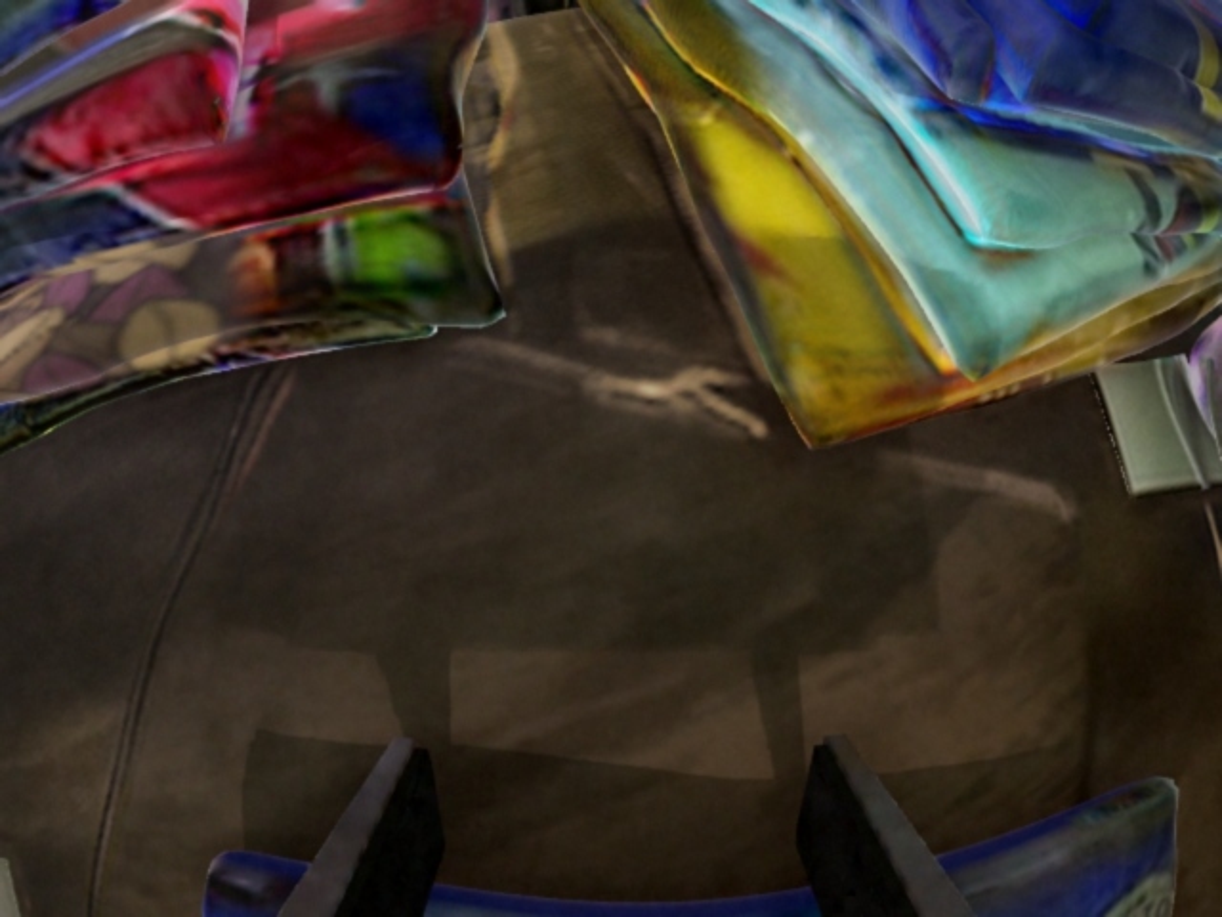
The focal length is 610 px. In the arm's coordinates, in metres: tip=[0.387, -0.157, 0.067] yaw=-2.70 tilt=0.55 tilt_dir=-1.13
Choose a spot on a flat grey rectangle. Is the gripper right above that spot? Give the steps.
Flat grey rectangle: pixel (1152, 409)
Spot straight below the gripper: (620, 794)
Offset right in the picture ≈ 0.168 m
Offset up in the picture ≈ 0.088 m
Picture right, in the arm's axes = (cos(yaw), sin(yaw)) = (cos(-2.70), sin(-2.70)) = (-0.904, -0.427)
Picture up, in the arm's axes = (-sin(yaw), cos(yaw)) = (0.427, -0.904)
Move = offset right × picture right + offset up × picture up = 0.168 × (-0.904, -0.427) + 0.088 × (0.427, -0.904) = (-0.114, -0.151) m
New position = tip + move = (0.387, -0.157) + (-0.114, -0.151) = (0.273, -0.308) m
Distance to move = √((-0.114)² + (-0.151)²) = 0.189 m
Lined up (within 0.02 m)? 0.189 ≥ 0.02, so no
